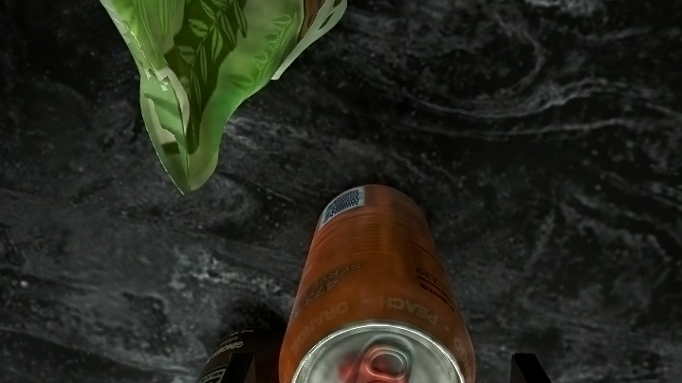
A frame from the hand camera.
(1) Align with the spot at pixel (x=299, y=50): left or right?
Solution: From what I can see, left.
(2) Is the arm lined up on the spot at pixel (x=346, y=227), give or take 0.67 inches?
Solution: Nope
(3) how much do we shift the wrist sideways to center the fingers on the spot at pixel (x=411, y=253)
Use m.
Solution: 0.011 meters right, approximately.
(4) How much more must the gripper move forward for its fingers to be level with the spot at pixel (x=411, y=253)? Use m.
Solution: Something like 0.017 meters.
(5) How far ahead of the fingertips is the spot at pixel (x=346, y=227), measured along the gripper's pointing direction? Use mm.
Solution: 46 millimeters in the pointing direction.
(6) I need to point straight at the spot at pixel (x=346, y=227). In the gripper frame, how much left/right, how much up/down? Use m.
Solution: Move the gripper 0.014 meters left and 0.034 meters up.
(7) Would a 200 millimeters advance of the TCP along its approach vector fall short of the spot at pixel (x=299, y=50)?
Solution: Nope
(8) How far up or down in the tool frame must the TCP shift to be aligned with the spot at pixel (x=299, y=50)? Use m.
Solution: The gripper's vertical error to the spot at pixel (x=299, y=50), expressed in its own frame, is 0.109 meters up.
